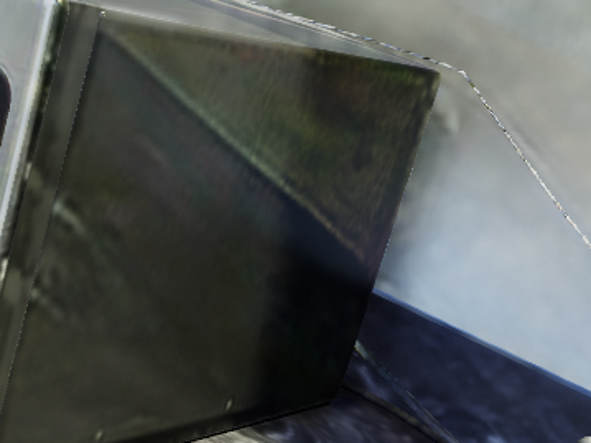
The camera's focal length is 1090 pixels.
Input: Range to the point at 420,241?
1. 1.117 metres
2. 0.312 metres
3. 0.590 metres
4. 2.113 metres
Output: 1
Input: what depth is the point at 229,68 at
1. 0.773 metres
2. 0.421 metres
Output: 1
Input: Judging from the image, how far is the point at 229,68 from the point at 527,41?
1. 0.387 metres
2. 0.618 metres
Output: 1
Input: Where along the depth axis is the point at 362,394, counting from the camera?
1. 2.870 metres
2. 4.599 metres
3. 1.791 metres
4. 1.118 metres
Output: 4
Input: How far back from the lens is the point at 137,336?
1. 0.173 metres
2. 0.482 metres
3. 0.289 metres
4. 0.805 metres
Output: 4
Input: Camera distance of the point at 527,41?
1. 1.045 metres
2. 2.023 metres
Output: 1
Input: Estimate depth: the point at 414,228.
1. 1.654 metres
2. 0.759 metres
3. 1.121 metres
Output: 3
